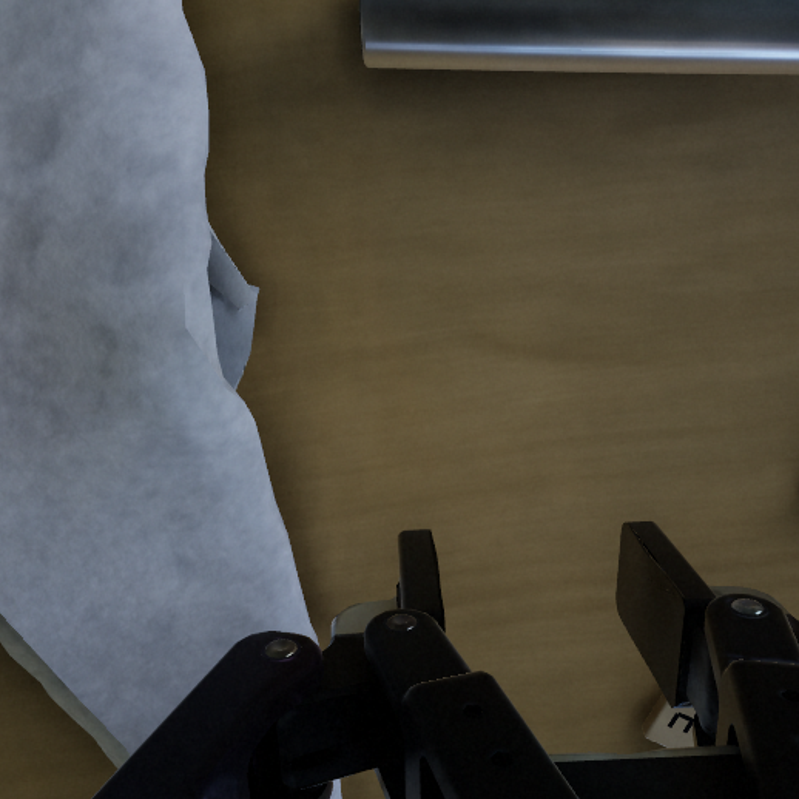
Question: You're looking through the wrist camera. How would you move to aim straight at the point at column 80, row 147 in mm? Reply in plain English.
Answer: Needs 86 mm to the left and 83 mm up to point at the point at column 80, row 147.

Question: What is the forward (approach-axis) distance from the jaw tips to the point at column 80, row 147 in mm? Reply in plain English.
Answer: 11 mm.

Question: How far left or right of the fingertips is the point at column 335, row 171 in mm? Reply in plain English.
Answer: Roughly 40 mm to the left for the point at column 335, row 171.

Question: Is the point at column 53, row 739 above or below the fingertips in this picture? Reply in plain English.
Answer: In the picture, the point at column 53, row 739 is below the fingertips.

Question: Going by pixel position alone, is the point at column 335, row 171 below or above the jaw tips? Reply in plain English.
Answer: In the image, the point at column 335, row 171 is above the jaw tips.

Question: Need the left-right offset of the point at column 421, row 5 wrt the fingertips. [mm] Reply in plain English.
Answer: My estimate is 21 mm to the left.

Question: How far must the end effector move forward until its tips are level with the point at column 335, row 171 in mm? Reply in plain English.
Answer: 46 mm along the approach axis.

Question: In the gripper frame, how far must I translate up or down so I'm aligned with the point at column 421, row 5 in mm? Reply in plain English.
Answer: Target offset 109 mm up.

